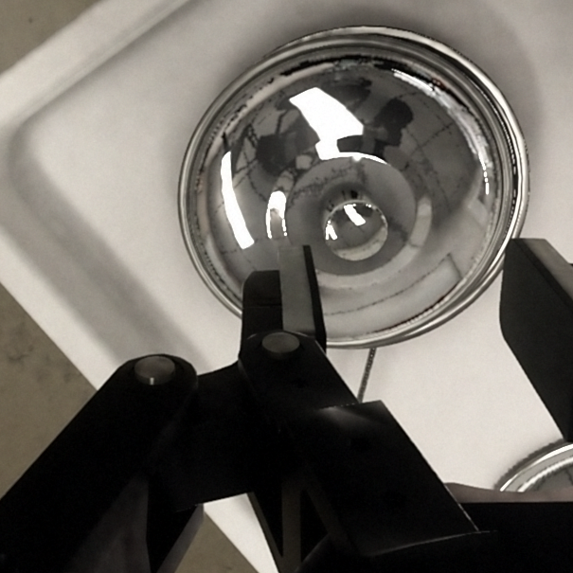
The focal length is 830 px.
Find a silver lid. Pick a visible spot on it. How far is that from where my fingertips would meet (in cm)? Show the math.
Where the fingertips would meet: pixel (403, 285), depth ~ 16.7 cm
Silver lid: pixel (369, 110), depth ~ 21.7 cm
Ahead = object depth - fingertip depth = 21.7 - 16.7 = 5.0 cm
Right of the fingertips ~ 0.2 cm
Down from the fingertips ~ -4.1 cm
Distance = sqrt(ahead**2 + right**2 + down**2) = sqrt(5.0**2 + 0.2**2 + (-4.1)**2) = 6.5 cm
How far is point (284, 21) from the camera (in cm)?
24.8
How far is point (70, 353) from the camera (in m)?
0.257
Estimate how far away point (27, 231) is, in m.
0.256
